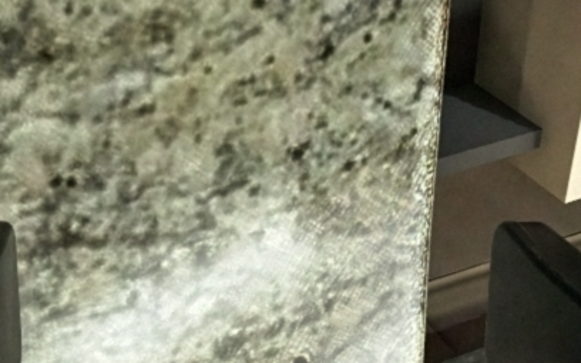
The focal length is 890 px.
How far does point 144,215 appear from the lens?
34.9 cm

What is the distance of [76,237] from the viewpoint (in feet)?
1.115

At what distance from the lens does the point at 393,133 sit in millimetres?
383

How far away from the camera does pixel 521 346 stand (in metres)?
0.117

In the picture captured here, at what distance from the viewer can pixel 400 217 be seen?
0.410 metres

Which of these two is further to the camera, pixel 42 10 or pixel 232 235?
pixel 232 235

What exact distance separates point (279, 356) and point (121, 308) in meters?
0.091

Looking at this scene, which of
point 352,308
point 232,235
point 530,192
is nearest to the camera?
point 232,235

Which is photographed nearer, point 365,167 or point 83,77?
point 83,77

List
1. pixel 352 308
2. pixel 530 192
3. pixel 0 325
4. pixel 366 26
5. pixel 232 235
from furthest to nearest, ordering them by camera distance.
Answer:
pixel 530 192
pixel 352 308
pixel 232 235
pixel 366 26
pixel 0 325

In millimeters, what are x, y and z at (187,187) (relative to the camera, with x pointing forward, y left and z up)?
(351, 41, -2)

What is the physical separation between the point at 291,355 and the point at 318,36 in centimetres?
16.1

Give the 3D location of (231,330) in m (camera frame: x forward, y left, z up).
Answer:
(0.401, 0.027, -0.068)

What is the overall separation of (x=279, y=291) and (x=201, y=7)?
142 mm

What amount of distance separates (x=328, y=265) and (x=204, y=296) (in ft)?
0.196

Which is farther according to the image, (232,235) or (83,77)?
(232,235)

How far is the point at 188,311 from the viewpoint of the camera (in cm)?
38.4

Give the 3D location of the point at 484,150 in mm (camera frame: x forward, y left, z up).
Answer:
(506, -106, 17)

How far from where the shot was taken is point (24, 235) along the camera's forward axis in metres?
0.330

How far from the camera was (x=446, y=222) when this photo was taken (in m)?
0.663

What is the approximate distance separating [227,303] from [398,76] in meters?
0.122

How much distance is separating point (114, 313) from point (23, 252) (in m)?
0.052

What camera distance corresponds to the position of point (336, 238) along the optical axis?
0.400 m
